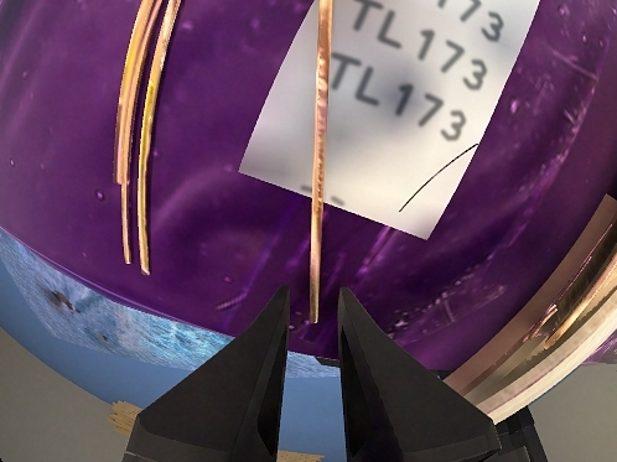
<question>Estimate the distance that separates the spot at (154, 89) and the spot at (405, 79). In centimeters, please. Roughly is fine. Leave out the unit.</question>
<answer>8</answer>
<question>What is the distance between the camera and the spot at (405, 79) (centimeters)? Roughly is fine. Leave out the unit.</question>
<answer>7</answer>
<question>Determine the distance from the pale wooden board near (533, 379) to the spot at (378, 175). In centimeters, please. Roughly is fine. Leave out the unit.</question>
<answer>14</answer>
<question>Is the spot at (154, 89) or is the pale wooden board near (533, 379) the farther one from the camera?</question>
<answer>pale wooden board near (533, 379)</answer>
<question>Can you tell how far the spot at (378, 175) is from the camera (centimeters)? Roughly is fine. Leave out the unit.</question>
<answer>9</answer>
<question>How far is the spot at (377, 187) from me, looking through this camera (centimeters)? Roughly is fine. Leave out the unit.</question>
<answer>9</answer>
